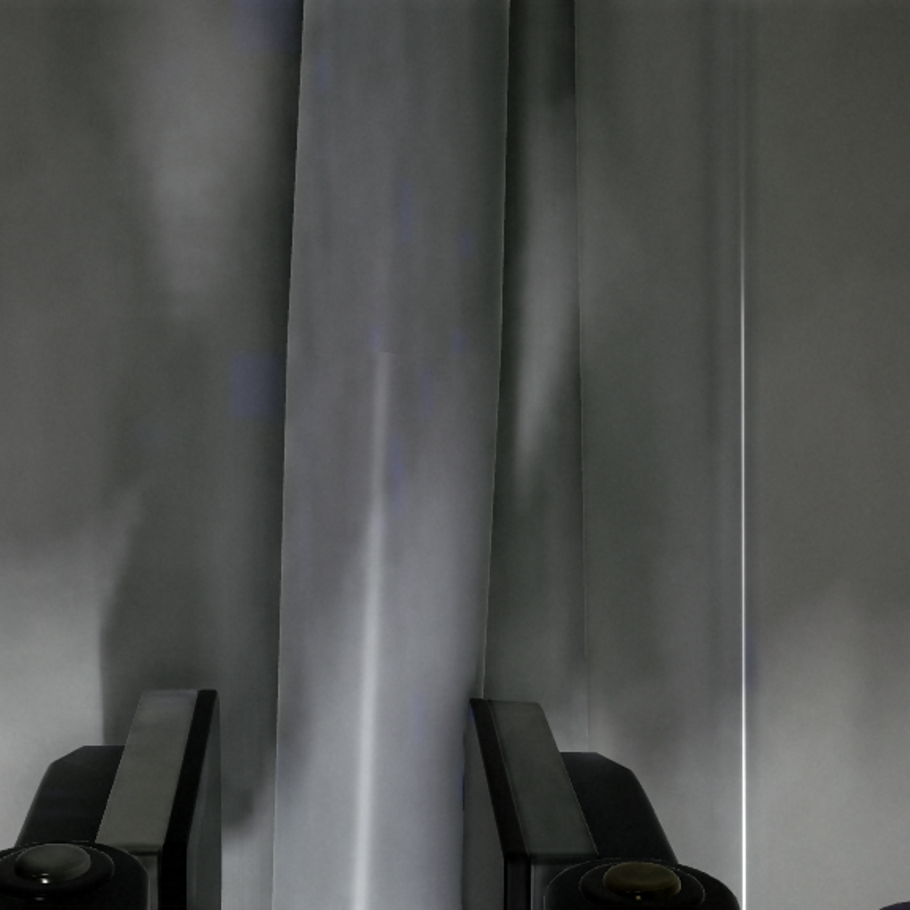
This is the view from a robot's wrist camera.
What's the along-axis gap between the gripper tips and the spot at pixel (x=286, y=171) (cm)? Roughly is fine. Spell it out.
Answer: one centimetre
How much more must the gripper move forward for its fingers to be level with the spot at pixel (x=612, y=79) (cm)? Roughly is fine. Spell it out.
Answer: one centimetre
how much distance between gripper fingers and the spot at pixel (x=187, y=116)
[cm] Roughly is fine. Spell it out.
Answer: six centimetres
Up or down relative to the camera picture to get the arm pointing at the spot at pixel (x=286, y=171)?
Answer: up
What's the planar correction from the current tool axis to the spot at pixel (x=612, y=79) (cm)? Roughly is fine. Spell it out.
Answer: two centimetres to the right, six centimetres up
